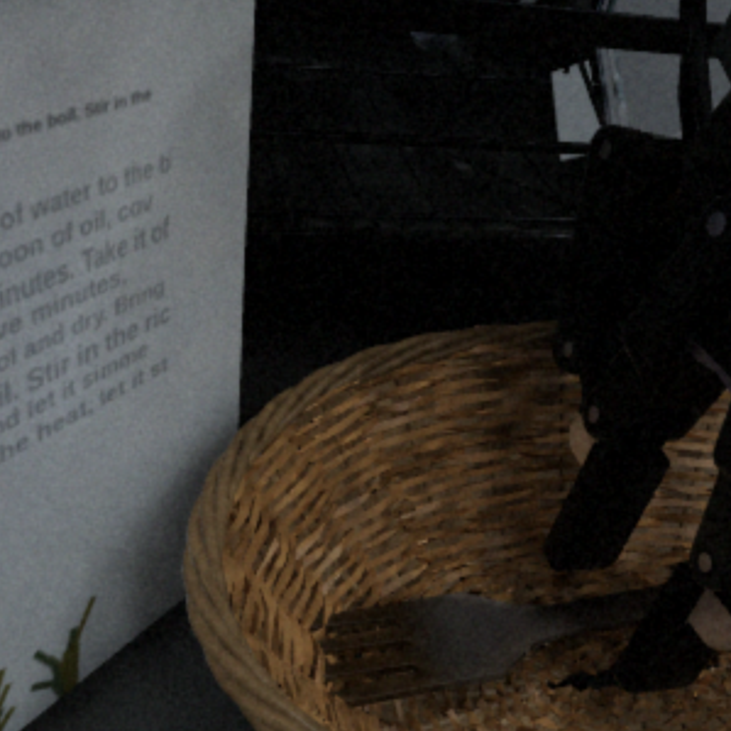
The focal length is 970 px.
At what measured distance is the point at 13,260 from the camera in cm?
16.2

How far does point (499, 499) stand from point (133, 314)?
0.119 m

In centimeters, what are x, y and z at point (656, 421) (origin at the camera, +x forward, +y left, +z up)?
(22.7, -7.0, -1.4)

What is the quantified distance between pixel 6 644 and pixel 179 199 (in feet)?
0.313

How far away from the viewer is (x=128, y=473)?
0.690ft

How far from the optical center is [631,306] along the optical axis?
24.6 centimetres

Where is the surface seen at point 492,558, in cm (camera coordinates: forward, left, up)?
(26.5, -3.6, -5.4)

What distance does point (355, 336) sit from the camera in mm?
365

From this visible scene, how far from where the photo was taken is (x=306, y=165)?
1.507 ft

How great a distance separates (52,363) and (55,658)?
0.245ft

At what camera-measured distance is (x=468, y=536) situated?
264mm

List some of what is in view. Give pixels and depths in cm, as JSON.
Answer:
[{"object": "utensil", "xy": [463, 653], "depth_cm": 21.8}]

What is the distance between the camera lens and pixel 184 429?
0.221 m

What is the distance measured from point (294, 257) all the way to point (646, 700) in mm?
181

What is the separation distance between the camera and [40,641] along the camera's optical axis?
8.19 inches
